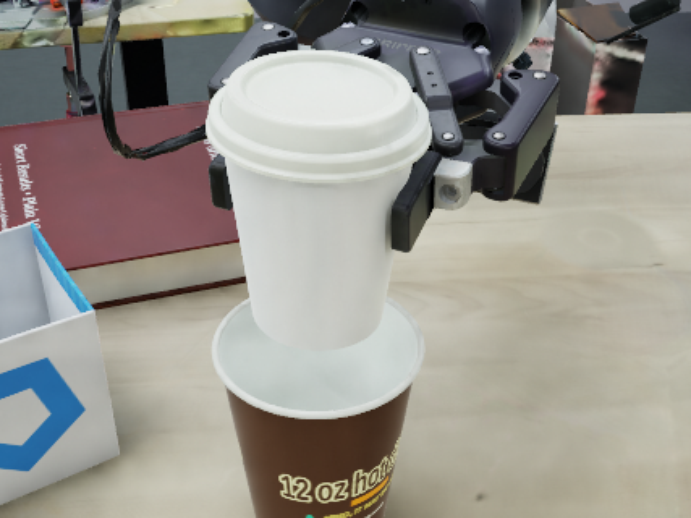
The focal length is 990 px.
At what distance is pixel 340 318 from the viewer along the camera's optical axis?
0.374 metres

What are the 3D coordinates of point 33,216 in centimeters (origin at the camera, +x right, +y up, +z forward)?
(-19.7, 2.7, 62.7)

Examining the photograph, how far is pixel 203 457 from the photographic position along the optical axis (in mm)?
508

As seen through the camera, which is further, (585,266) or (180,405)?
(585,266)

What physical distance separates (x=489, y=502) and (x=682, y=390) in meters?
0.145

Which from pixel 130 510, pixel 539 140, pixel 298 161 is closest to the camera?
pixel 298 161

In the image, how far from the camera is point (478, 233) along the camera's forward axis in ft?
2.257

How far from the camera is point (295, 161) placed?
1.059ft

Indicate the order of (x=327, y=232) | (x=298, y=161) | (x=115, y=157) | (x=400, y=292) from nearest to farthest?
(x=298, y=161) → (x=327, y=232) → (x=400, y=292) → (x=115, y=157)

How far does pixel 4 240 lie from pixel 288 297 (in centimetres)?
21.3

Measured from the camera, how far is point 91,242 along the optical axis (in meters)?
0.604

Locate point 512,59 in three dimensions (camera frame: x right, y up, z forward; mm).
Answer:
(84, 100, 495)

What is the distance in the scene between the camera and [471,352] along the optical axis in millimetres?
581

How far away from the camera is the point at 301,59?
1.227 feet

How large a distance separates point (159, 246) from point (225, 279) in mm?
52

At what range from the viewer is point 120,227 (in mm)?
618

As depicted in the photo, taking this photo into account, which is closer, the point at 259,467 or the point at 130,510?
the point at 259,467

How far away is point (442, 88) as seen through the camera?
393mm

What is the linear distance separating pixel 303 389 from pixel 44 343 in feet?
0.398

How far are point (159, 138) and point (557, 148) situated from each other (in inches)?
12.47

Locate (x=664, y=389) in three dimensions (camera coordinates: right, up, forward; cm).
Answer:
(18.0, -7.4, 55.5)

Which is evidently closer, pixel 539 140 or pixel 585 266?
pixel 539 140

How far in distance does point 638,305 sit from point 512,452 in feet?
0.534
